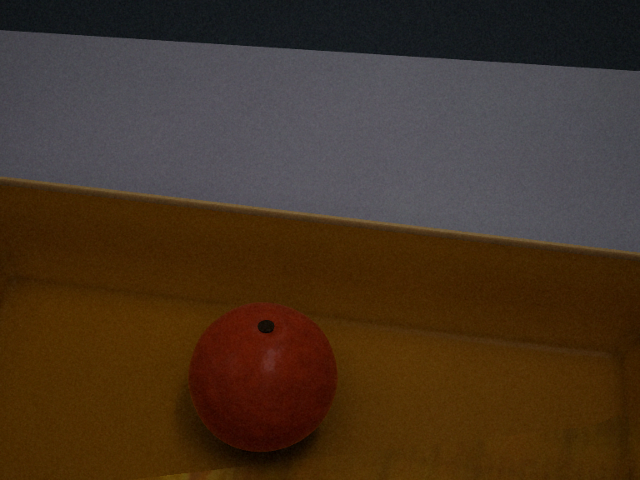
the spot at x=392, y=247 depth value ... 68.4 cm
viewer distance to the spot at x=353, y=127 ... 82.5 cm
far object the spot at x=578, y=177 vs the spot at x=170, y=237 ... the spot at x=578, y=177
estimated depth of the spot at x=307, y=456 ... 63.4 cm
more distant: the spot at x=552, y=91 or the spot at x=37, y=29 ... the spot at x=37, y=29
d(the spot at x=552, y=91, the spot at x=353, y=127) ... 14.5 cm
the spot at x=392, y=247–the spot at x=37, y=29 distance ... 159.0 cm
